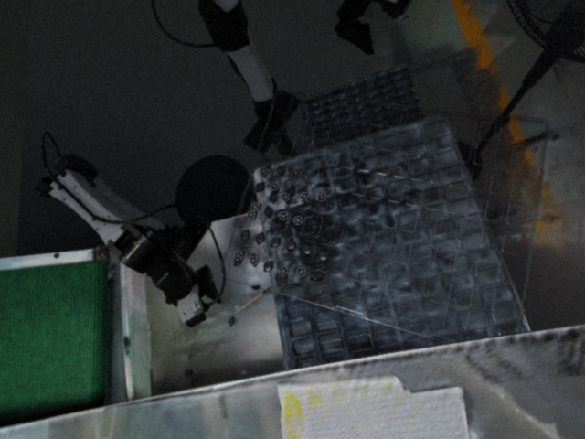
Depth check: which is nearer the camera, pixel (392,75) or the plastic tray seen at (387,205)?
The plastic tray seen at (387,205).
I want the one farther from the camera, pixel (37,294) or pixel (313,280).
Pixel (37,294).
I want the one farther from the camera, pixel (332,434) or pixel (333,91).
Pixel (333,91).
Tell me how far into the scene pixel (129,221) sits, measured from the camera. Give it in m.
0.662 meters.
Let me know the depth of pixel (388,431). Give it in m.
0.446 meters.
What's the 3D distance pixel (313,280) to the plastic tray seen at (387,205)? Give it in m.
0.195 meters.
